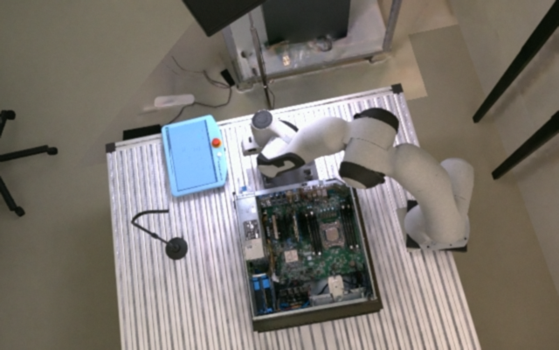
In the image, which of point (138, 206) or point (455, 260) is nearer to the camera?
point (138, 206)

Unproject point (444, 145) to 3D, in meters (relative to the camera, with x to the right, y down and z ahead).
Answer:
(0.869, -0.154, 2.533)

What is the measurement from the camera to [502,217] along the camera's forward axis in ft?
7.857

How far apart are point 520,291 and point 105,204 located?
84.13 inches

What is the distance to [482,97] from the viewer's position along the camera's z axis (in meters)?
2.600

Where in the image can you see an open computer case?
[302,264]

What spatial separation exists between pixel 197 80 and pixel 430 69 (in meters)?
1.314

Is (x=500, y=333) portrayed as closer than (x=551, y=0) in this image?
No

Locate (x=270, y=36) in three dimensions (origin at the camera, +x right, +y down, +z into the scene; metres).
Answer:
(-0.049, -0.747, 2.588)

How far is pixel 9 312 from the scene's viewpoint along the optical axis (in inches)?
95.77

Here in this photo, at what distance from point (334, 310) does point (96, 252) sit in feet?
4.922

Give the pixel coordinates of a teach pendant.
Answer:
[191,172]

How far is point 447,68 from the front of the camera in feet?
8.755

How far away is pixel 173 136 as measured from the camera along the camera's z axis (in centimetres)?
187.5

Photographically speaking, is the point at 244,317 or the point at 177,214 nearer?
the point at 244,317

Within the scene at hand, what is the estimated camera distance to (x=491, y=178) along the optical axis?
96.81 inches

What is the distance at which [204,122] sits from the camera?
6.188 feet

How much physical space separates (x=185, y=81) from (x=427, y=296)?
1.802 metres

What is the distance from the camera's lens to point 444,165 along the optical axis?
4.565 feet
